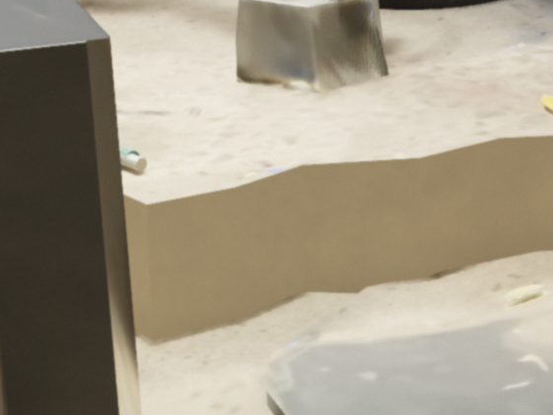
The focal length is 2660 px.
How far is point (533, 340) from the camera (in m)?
2.494
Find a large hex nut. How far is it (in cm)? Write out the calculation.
Location: (343, 29)
Edges: (235, 36), (380, 17)
Size in the image = sqrt((380 - 235)**2 + (36 - 17)**2) = 146 px
True size ~ 15.4 cm
Depth = focal length * true size / size in the image = 2660 * 15.4 / 146 = 280.6 cm
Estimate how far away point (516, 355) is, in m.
2.470
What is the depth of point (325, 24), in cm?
277.6
